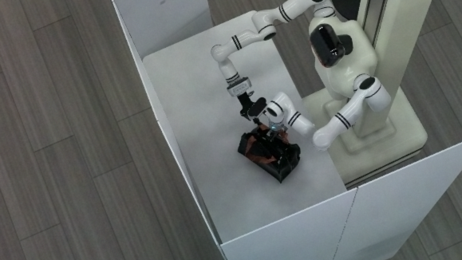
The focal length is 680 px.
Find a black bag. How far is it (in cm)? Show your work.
Pixel: (262, 159)
Edges: (248, 132), (295, 167)
Size in pixels = sqrt((295 - 248)**2 + (167 - 132)**2) = 59 px
True size ~ 26.4 cm
Distance from the camera = focal length * true size / size in pixels = 680 * 26.4 / 59 = 304.3 cm
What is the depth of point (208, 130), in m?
3.035
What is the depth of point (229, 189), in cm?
297.2
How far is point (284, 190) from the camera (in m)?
2.959
